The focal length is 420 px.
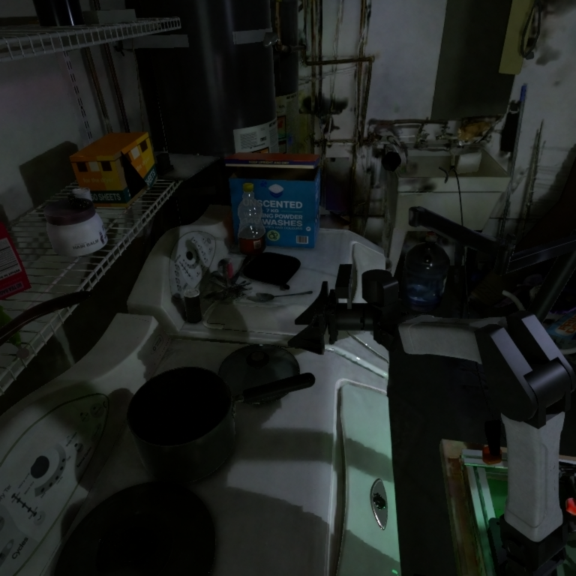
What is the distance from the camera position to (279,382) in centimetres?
79.7

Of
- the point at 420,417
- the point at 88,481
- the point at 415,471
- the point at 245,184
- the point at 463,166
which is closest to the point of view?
the point at 88,481

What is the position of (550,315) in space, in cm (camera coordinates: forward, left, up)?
(210.4, -130.5, -13.6)

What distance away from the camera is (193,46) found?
1.454 metres

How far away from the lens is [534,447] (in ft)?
1.837

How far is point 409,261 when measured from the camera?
2538 mm

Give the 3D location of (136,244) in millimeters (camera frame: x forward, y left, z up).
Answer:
(1677, 598, 171)

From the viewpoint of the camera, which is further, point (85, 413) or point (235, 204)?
point (235, 204)

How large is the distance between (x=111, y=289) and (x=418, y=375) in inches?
60.86

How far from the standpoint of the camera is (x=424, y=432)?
1.910 meters

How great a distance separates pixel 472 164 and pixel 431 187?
1.324ft

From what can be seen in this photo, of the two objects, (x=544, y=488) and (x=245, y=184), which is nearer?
(x=544, y=488)

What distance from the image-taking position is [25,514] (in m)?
0.652

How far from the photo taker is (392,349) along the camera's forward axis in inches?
30.64

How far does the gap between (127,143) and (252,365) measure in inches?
24.49

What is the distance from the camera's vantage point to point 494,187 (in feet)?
7.130

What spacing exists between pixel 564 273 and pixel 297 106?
5.840ft

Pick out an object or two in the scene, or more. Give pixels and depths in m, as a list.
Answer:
- orange box (129, 174): 1.039 m
- dark can (189, 297): 1.100 m
- dark pot holder (261, 266): 1.372 m
- white jar (66, 235): 0.811 m
- water jug (430, 280): 2.506 m
